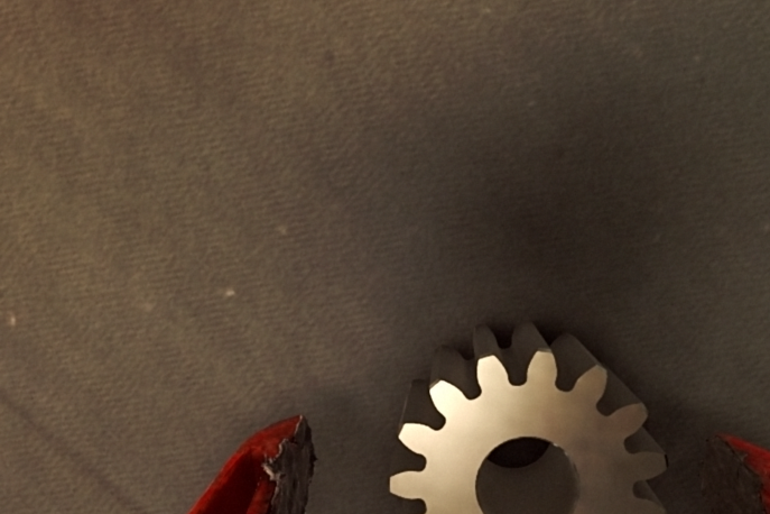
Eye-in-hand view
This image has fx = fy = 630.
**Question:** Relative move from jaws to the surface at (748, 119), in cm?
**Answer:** About 4.3 centimetres right, 5.0 centimetres up and 3.4 centimetres forward.

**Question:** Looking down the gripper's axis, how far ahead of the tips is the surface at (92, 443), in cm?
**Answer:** Around 1.7 centimetres to go.

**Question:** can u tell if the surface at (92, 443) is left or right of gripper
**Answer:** From what I can see, left.

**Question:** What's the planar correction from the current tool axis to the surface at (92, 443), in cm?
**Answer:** The sideways and vertical offset from the gripper's axis to the surface at (92, 443) is 8.0 centimetres left and 1.1 centimetres down.

